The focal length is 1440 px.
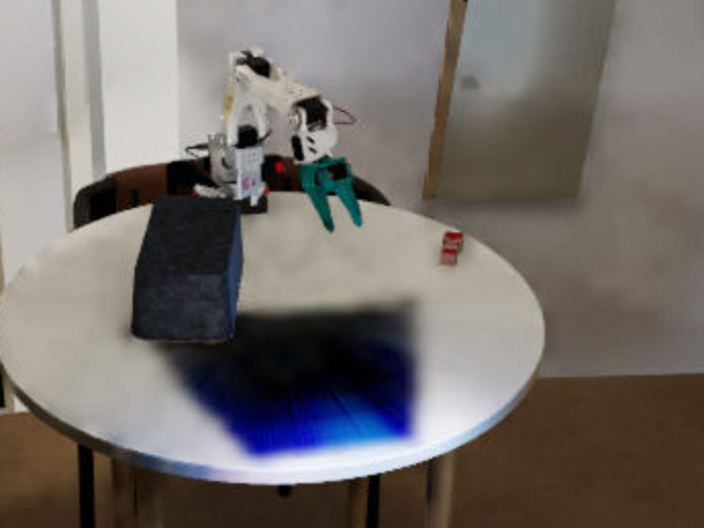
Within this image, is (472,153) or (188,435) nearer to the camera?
(188,435)

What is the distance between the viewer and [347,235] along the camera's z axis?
2.139 meters

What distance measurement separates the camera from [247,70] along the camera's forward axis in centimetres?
201.3

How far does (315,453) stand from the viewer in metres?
1.648

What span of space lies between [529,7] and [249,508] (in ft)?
3.594

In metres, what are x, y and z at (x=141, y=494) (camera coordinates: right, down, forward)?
(-0.259, 0.284, 1.780)

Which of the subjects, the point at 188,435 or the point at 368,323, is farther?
the point at 368,323

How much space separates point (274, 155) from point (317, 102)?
11.44 inches

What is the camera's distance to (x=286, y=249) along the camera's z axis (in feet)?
6.859

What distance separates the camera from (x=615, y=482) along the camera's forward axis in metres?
2.856

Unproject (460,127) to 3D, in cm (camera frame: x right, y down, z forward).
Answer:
(21.4, -27.1, 284.4)

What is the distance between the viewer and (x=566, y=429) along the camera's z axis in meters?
3.013

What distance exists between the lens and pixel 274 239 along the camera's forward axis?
2.118 m

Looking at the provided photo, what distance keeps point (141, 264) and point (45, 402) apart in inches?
8.79

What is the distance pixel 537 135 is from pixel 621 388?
64.3 cm

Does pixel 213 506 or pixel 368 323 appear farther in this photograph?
pixel 213 506

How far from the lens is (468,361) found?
1.836 meters

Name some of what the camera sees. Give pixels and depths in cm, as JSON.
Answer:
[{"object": "tall rectangular panel", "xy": [519, 27], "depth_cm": 275.9}, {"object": "bin", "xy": [180, 288], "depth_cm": 181.8}]
